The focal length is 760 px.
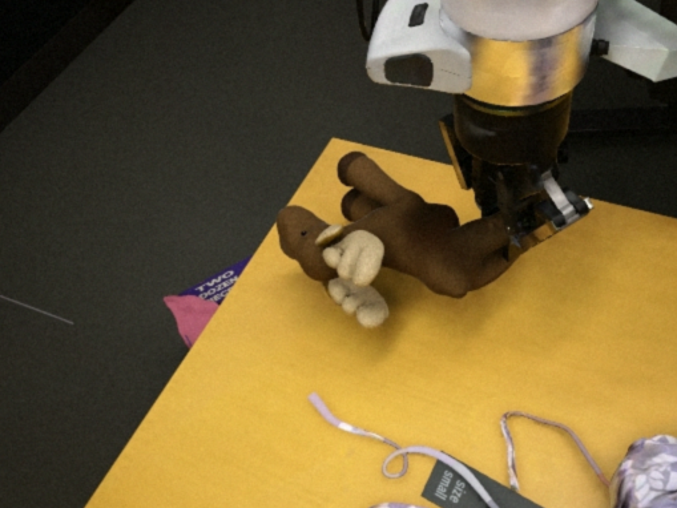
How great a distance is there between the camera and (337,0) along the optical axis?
7.494 ft

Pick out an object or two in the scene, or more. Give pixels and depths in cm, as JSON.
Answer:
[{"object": "brown plush moose", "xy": [373, 202], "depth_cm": 66.7}]

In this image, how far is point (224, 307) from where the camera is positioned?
68.6 cm

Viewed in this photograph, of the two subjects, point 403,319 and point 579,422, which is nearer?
point 579,422

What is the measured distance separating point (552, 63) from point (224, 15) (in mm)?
2060

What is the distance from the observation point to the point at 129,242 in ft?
5.852

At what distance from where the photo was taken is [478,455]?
22.34 inches

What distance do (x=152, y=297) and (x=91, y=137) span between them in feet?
2.004

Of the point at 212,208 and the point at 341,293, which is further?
the point at 212,208

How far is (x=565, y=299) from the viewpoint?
641mm

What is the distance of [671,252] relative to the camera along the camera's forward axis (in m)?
0.656

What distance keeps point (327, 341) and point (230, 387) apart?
91mm

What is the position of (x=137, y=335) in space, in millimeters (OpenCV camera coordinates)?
(-428, 174, 1612)

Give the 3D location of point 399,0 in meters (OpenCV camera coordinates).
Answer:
(0.039, -0.160, 0.476)

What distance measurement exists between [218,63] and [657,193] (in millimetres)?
1237

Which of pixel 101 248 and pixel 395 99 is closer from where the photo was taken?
pixel 101 248

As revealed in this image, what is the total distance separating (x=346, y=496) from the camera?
0.562 m

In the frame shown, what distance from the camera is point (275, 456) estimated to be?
1.934ft
